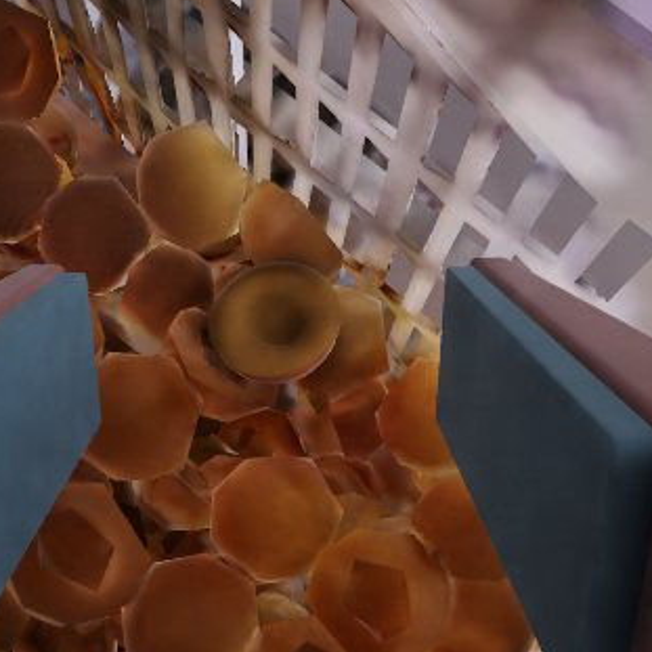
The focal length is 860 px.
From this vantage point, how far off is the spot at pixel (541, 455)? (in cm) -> 6.4 cm
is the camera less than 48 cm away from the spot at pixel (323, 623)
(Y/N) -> Y
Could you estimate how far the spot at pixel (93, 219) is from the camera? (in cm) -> 25.3 cm
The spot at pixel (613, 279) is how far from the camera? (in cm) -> 42.4 cm
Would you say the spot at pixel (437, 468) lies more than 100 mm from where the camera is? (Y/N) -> Y
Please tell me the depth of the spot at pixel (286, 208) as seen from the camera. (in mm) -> 244 mm
